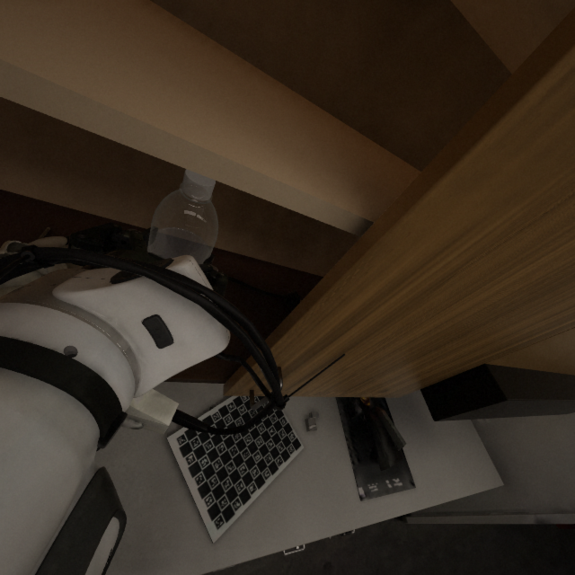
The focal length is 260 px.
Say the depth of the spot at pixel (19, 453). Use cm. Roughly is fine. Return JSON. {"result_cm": 8}
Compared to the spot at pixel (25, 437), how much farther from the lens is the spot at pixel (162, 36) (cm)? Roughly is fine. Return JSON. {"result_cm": 17}
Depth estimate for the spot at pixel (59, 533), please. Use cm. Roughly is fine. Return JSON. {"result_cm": 11}
